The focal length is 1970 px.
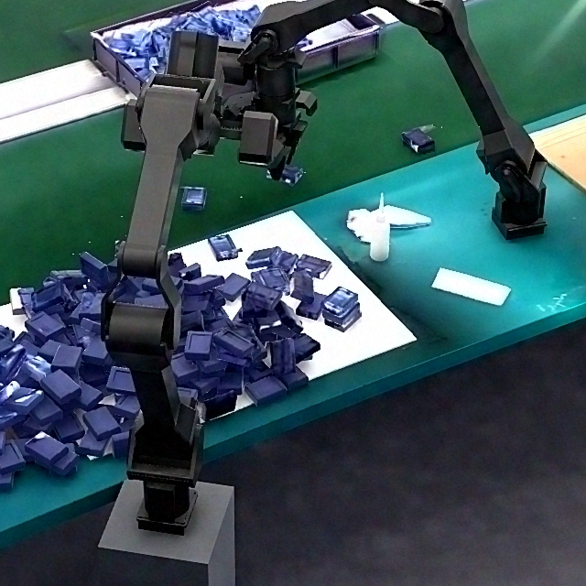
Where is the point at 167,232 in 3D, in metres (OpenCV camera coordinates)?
(-0.139, -0.067, 2.175)

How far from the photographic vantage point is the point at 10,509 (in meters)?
2.483

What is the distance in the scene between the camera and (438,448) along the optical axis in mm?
3673

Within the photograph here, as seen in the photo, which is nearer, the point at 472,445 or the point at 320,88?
the point at 320,88

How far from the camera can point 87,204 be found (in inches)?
118.84

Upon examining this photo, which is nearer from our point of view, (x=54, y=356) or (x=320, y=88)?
(x=54, y=356)

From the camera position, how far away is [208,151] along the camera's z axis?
2.337 m

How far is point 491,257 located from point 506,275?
0.046 metres

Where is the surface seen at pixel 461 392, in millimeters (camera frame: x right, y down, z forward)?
(326, 192, 3800)

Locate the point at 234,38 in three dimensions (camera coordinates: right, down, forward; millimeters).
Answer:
(-98, -427, 3304)

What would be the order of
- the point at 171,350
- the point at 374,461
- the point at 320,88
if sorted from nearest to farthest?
the point at 171,350 → the point at 320,88 → the point at 374,461

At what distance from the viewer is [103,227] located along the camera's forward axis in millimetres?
2972

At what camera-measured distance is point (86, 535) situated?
3486mm

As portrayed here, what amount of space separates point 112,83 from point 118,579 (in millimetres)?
1089

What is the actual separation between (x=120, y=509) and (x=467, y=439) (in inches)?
52.14

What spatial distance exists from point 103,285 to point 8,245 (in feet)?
0.804

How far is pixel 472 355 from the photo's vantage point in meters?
2.765

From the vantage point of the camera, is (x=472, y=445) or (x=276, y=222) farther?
(x=472, y=445)

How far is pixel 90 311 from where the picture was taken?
8.818 ft

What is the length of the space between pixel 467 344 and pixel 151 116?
2.403ft

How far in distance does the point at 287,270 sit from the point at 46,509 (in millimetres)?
569

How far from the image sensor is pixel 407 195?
303.5cm

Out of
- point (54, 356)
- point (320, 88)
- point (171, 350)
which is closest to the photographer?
point (171, 350)
